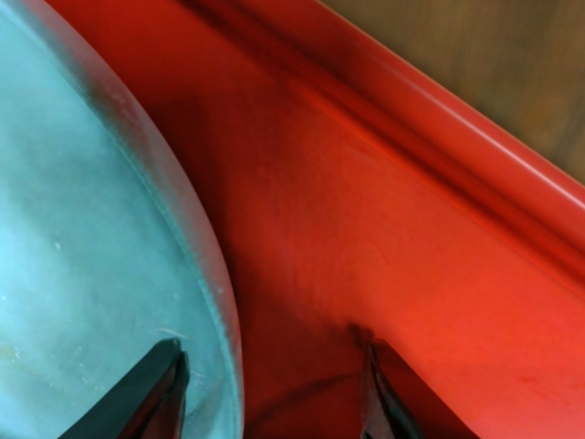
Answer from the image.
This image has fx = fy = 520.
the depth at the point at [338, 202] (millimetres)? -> approx. 95 mm
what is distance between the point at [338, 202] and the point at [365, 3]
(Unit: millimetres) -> approx. 33 mm
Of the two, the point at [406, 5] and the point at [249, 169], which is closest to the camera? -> the point at [406, 5]
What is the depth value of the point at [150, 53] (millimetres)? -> approx. 98 mm
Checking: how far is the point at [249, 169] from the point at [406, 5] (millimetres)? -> approx. 39 mm
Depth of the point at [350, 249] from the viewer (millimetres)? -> approx. 98 mm
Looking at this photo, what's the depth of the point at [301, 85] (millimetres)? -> approx. 88 mm
